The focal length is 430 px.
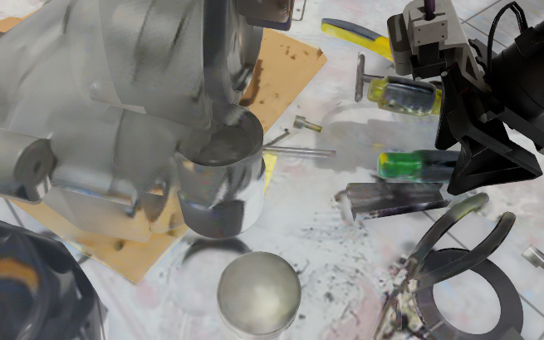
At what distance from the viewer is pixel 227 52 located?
0.32 meters

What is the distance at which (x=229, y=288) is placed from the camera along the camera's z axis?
0.943ft

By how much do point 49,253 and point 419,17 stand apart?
0.915ft

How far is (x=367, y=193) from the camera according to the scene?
410mm

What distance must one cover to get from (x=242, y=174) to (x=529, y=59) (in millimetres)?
215

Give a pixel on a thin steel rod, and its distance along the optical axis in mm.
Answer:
[313, 151], 431 mm

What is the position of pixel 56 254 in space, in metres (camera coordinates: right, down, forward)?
(-0.145, 0.057, 0.290)

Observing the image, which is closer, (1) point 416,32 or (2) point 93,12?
(1) point 416,32

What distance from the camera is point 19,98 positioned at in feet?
1.02

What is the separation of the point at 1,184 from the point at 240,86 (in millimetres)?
186

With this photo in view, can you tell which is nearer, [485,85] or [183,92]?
[183,92]

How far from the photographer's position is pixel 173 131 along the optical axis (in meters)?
0.29

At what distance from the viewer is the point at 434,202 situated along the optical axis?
0.40 m

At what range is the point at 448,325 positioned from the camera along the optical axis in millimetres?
340

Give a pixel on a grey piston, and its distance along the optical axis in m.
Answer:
[264,294], 0.285 m

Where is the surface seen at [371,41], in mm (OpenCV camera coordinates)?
(124, -158, 529)

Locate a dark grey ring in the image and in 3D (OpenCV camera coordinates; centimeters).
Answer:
(426, 312), at (12.6, 11.7, 34.5)

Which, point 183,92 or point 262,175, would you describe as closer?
point 183,92

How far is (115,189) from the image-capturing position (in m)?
0.30

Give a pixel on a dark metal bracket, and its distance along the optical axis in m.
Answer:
(357, 194), 0.409 m

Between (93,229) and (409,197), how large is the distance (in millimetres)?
286
